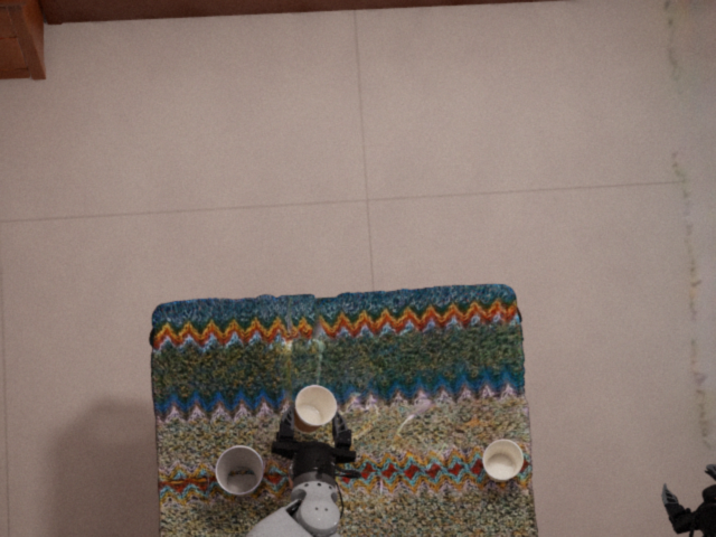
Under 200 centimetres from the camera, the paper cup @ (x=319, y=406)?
nope
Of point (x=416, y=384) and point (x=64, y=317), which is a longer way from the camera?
point (x=64, y=317)
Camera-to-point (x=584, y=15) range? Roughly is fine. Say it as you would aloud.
five hundred fifty-eight centimetres
